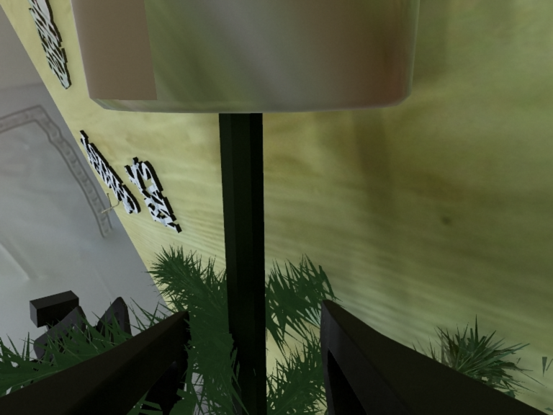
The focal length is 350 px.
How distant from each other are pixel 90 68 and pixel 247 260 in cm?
5.7

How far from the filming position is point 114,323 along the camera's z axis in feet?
0.383

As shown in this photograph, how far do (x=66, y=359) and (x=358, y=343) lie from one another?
10.4cm

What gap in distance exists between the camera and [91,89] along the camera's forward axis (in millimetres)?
63

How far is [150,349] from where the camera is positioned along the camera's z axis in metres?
0.073

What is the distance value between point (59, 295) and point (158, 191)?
0.698ft

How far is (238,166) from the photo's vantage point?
0.288ft

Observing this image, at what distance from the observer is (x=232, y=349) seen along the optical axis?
105mm

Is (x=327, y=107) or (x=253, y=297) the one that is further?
(x=253, y=297)

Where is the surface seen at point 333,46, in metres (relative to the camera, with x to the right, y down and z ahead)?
(0.009, -0.024, 0.052)

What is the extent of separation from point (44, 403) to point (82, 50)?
5.7 centimetres

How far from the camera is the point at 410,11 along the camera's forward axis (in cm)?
6.1

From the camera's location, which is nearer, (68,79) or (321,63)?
(321,63)

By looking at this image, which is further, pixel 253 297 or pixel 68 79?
pixel 68 79

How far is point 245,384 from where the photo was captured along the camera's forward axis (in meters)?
0.106

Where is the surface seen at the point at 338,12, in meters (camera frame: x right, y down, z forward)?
(0.009, -0.028, 0.051)

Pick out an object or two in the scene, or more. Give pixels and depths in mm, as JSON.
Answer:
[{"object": "small green artificial tree", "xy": [365, 70], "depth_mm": 56}]

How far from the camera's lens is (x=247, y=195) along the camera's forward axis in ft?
0.296
